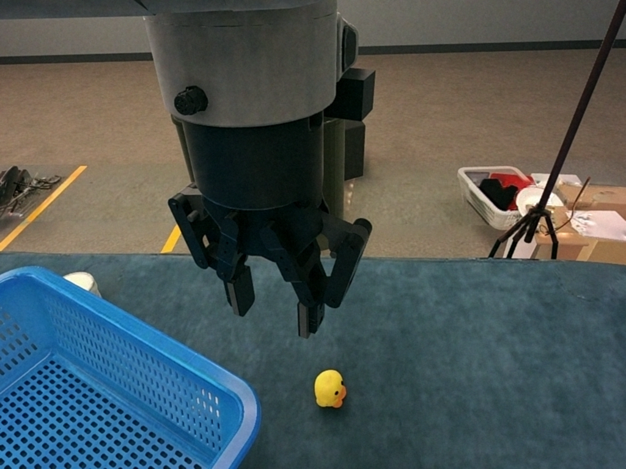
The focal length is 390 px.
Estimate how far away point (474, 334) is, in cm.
46.3
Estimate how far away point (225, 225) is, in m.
0.241
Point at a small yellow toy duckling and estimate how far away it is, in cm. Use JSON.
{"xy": [331, 387], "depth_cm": 38.6}
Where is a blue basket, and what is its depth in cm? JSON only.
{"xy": [48, 310], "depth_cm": 43.3}
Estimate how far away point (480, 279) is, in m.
0.530
